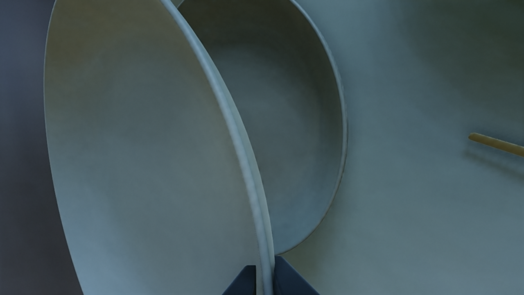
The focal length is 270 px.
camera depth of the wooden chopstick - 12.4 centimetres
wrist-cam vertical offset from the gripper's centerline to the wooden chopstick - up 2.9 centimetres
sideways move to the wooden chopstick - right 10.5 centimetres
